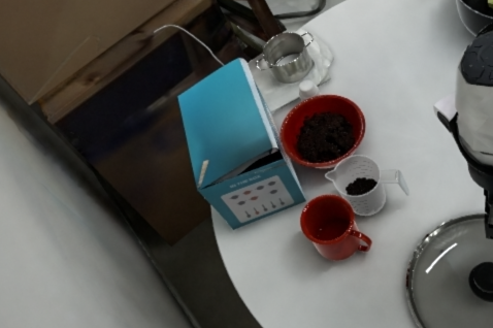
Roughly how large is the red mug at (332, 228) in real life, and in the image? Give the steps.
Physical size ≈ 11.3 cm
Opposite edges: (314, 198), (349, 256)
Apparent size = √((349 − 314)² + (256 − 198)²) = 68 px
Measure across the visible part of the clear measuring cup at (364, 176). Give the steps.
Physical size ≈ 10.0 cm
Opposite edges: (348, 156), (385, 201)
Apparent size = √((385 − 348)² + (201 − 156)²) = 58 px
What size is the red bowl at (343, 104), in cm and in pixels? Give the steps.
Physical size ≈ 16.2 cm
Opposite edges: (280, 131), (365, 131)
Apparent size = 365 − 280 = 85 px
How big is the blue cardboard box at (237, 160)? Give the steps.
Physical size ≈ 28.4 cm
Opposite edges: (205, 78), (261, 218)
Apparent size = √((261 − 205)² + (218 − 78)²) = 151 px
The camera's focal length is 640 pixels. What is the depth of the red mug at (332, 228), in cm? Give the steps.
Distance = focal length × physical size / apparent size = 640 × 11.3 / 68 = 106.4 cm
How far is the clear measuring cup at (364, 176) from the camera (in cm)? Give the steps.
Distance = focal length × physical size / apparent size = 640 × 10.0 / 58 = 110.3 cm
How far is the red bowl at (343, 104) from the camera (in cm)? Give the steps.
Distance = focal length × physical size / apparent size = 640 × 16.2 / 85 = 122.0 cm
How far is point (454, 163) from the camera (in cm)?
112.6
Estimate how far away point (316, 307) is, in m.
1.062
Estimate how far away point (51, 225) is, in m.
1.204
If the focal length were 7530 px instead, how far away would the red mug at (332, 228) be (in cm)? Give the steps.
Distance = focal length × physical size / apparent size = 7530 × 11.3 / 68 = 1251.3 cm
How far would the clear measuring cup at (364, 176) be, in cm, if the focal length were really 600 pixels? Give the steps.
Distance = focal length × physical size / apparent size = 600 × 10.0 / 58 = 103.4 cm
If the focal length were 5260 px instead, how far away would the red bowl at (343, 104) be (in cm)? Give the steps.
Distance = focal length × physical size / apparent size = 5260 × 16.2 / 85 = 1002.5 cm
